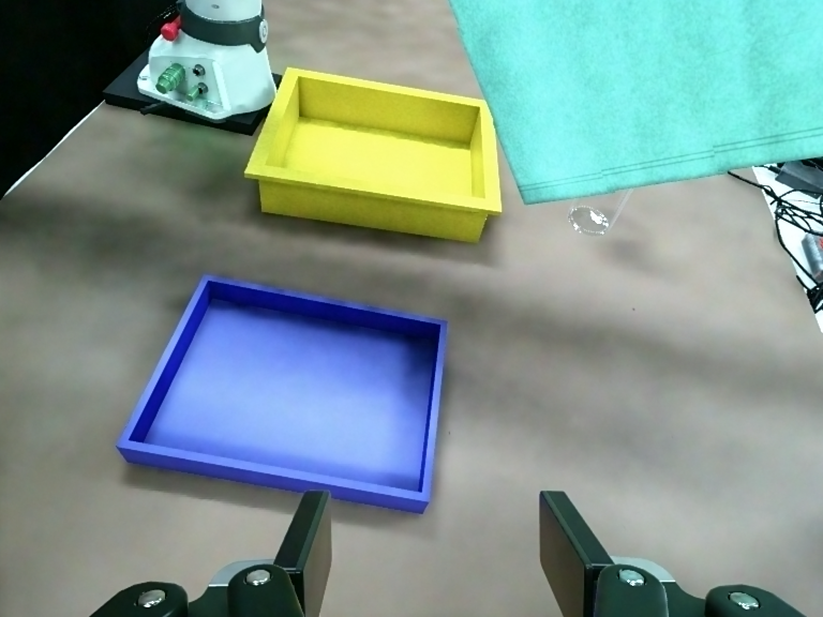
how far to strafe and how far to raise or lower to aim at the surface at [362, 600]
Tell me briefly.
About 0.051 m left and 0.234 m down.
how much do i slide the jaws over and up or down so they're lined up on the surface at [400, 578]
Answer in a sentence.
Adjust 0.017 m left and 0.223 m down.
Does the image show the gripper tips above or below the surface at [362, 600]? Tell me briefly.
The gripper tips appear above the surface at [362, 600] in the image.
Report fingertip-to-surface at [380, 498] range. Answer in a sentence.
The surface at [380, 498] is 0.386 m away.
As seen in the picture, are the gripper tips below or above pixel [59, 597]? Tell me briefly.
The gripper tips appear above pixel [59, 597] in the picture.
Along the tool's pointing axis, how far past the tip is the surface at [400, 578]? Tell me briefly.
0.329 m along the approach axis.
